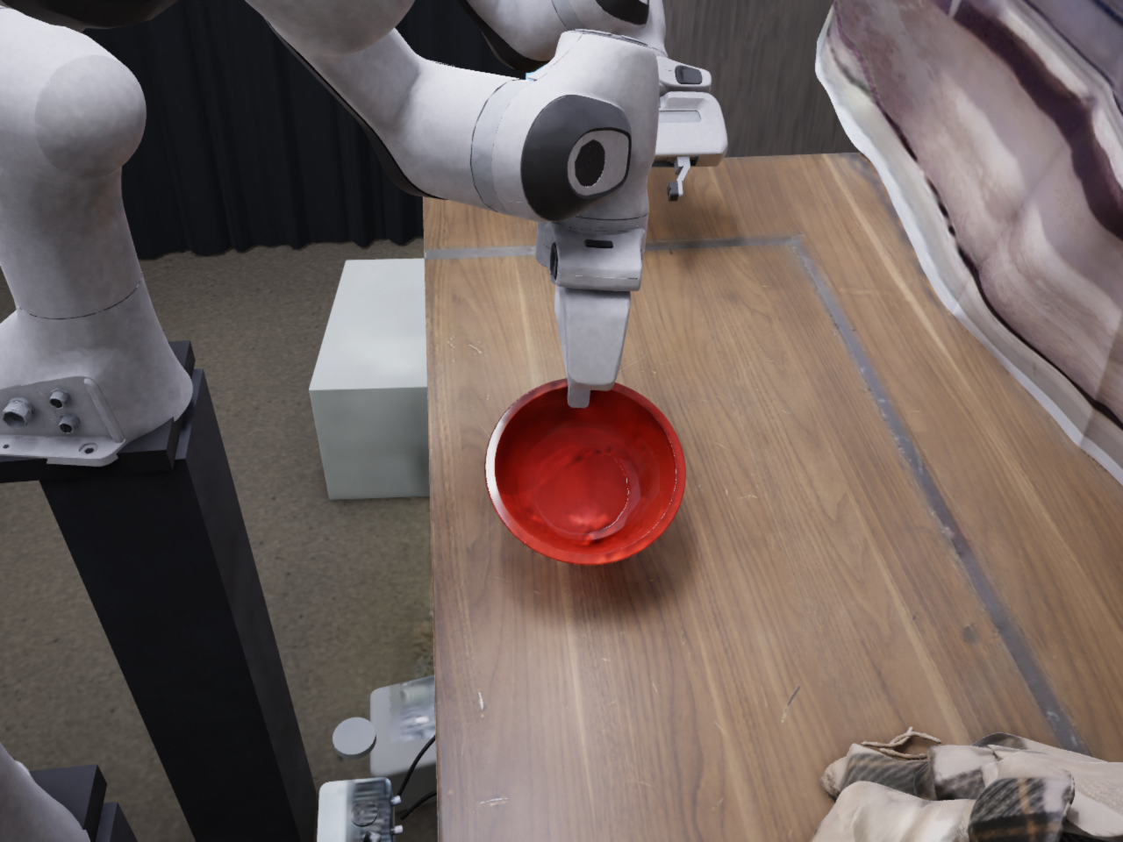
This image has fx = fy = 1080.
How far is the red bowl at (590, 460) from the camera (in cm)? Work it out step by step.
True span ≈ 16.7 cm
Edge pixels: (484, 463), (685, 481)
Span in the image = √((685 − 484)² + (481 − 463)²) = 202 px
Distance = focal length × true span / span in the image = 1080 × 16.7 / 202 = 89.3 cm
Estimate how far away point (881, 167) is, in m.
1.469
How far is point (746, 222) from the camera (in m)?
1.377
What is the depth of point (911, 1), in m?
1.394
